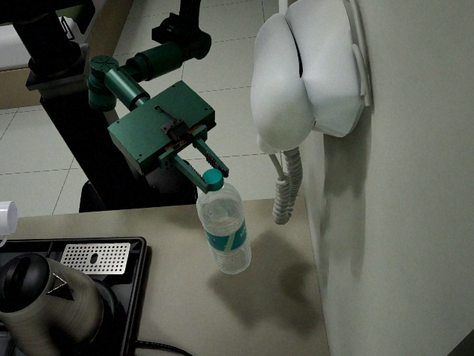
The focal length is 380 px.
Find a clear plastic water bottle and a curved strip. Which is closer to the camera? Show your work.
Clear plastic water bottle: pixel (225, 246), depth ≈ 64.7 cm
Curved strip: pixel (362, 56), depth ≈ 27.8 cm
Comparison: 27.8 < 64.7
Answer: curved strip
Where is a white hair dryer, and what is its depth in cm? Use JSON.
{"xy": [269, 84], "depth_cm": 31.3}
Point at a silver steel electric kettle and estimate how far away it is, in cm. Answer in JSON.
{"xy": [49, 316], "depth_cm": 57.8}
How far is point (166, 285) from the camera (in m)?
0.768
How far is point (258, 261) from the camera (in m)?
0.767
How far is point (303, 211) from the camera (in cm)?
82.5
